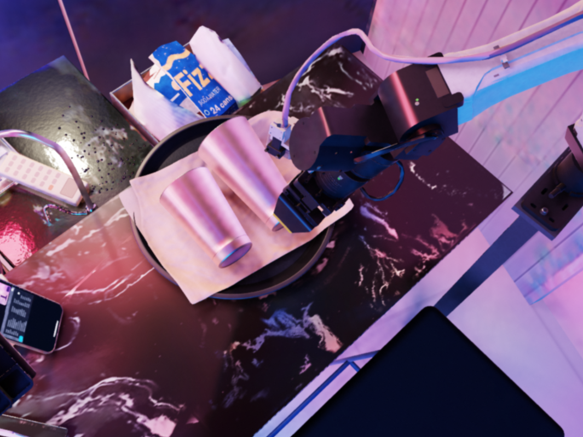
Given 2000 millimeters, is the wider silver shaker tin at pixel x=257, y=181 nearer the camera than that? (yes/no)
Answer:
yes
What's the depth to the bar stool at pixel x=379, y=420 (mm)?
Answer:
1168 millimeters
Who is nearer to the camera, the silver tap at pixel x=42, y=140 or the white remote control at pixel x=57, y=189?
Answer:
the silver tap
Is the smaller silver shaker tin at pixel x=205, y=198 more in the foreground than point x=363, y=394? (yes/no)
Answer:
yes
